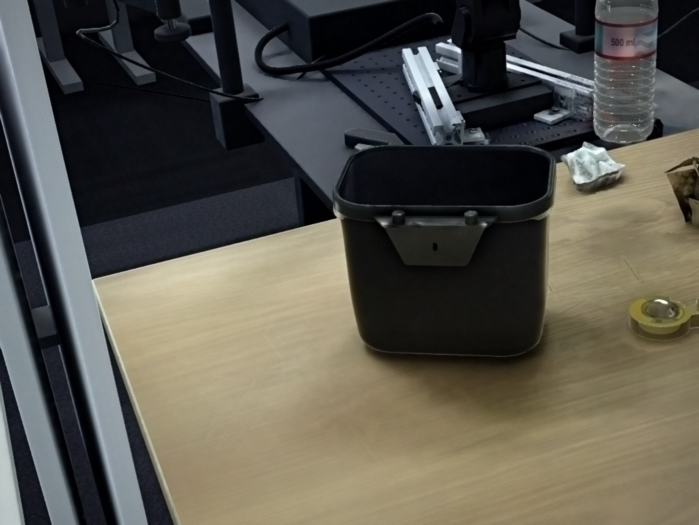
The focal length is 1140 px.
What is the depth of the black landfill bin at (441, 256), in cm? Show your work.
Physical span ≈ 19.4 cm
Edge pixels: (444, 144), (444, 354)
Apparent span = 354 - 144 = 210 px
Distance = focal length · physical span / apparent span = 1140 · 19.4 / 210 = 105.3 cm
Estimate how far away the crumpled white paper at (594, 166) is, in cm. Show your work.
Physical span ≈ 5.7 cm
Edge pixels: (583, 143), (604, 185)
Apparent span = √((604 - 583)² + (185 - 143)²) = 47 px
Distance = focal length · physical span / apparent span = 1140 · 5.7 / 47 = 138.3 cm
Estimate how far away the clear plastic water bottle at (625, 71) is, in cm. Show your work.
Physical span ≈ 6.3 cm
Edge pixels: (594, 71), (655, 72)
Apparent span = √((655 - 594)² + (72 - 71)²) = 61 px
Distance = focal length · physical span / apparent span = 1140 · 6.3 / 61 = 117.7 cm
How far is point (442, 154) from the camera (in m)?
1.064
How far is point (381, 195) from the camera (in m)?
1.093
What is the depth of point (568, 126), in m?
1.556
